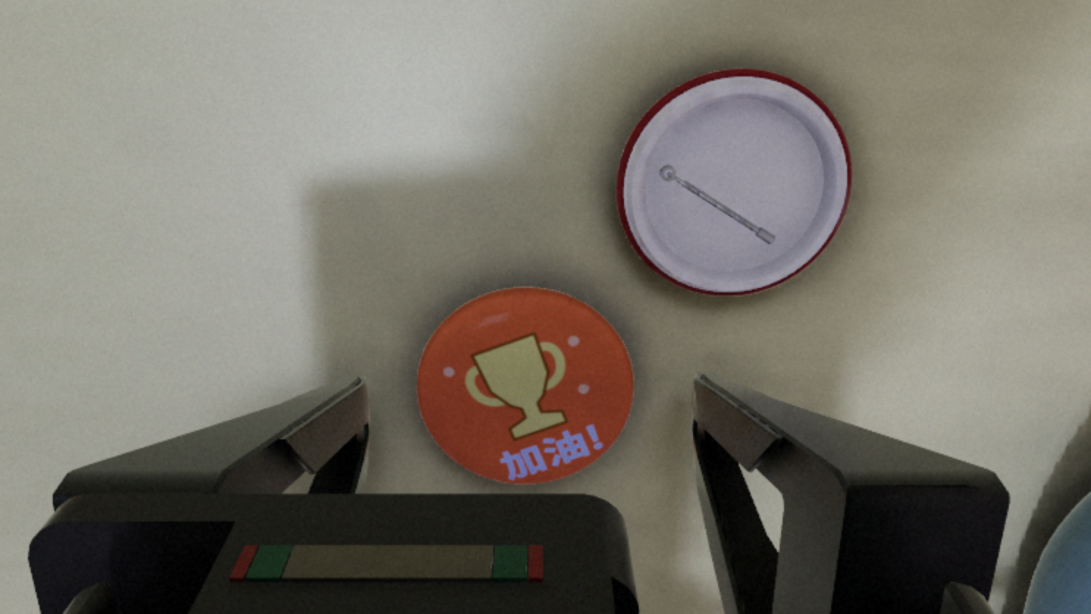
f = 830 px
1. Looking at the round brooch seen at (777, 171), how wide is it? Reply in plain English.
About 50 mm, judging by the image.
